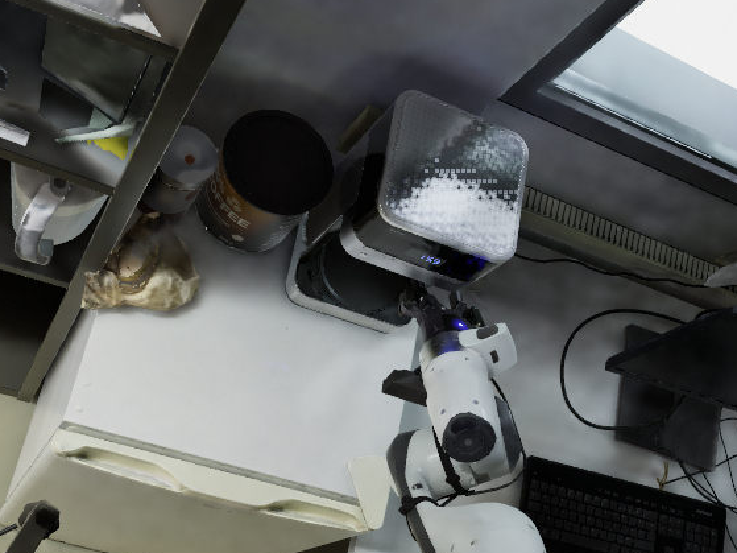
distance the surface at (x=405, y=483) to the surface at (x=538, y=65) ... 0.64 meters
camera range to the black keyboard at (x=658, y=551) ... 1.87 meters
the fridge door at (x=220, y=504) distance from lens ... 1.51 meters
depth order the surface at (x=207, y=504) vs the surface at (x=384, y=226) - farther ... the surface at (x=207, y=504)
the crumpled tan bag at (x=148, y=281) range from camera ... 1.47 meters
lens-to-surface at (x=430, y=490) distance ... 1.36 meters
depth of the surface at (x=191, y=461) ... 1.49 meters
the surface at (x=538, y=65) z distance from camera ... 1.52 meters
